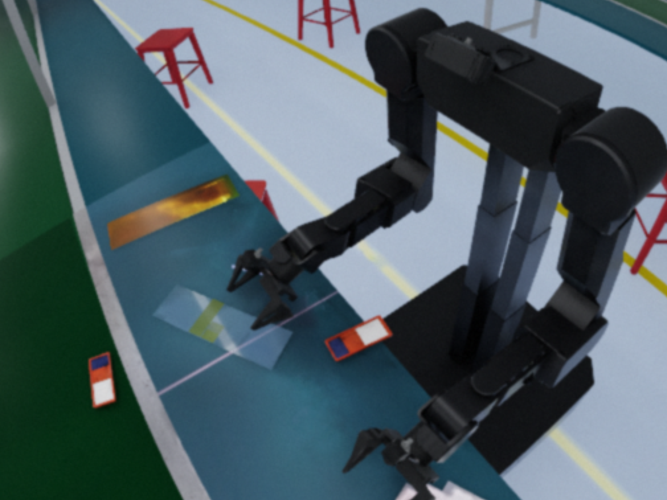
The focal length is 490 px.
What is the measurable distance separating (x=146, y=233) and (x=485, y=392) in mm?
909

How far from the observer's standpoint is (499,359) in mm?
697

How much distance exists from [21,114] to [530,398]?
2.281 metres

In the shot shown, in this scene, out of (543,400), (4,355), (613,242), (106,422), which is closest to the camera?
(613,242)

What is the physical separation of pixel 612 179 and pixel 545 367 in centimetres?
36.2

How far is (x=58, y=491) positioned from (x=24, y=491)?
0.292 ft

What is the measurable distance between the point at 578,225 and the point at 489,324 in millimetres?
582

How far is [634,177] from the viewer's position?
481 millimetres

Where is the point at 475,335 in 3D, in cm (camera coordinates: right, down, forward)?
(39.7, 23.7, 131.0)

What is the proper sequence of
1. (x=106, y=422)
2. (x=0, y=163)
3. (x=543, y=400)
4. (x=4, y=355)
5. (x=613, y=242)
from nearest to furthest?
(x=613, y=242), (x=106, y=422), (x=4, y=355), (x=543, y=400), (x=0, y=163)

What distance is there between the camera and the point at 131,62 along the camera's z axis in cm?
196.4

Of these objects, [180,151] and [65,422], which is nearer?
[65,422]

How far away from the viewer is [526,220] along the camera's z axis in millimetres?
865

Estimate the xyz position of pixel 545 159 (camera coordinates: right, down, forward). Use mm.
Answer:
(275, -120, 588)

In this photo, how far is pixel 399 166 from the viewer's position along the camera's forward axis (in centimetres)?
105.3

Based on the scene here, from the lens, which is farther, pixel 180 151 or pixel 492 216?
pixel 180 151

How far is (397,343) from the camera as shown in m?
1.469

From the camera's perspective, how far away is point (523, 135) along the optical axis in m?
0.603

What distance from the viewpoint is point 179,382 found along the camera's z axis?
0.900 m

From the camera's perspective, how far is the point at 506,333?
1.153 meters

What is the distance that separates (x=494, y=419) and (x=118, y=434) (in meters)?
0.979

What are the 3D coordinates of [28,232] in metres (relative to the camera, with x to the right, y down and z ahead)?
(-0.911, -0.062, 1.268)
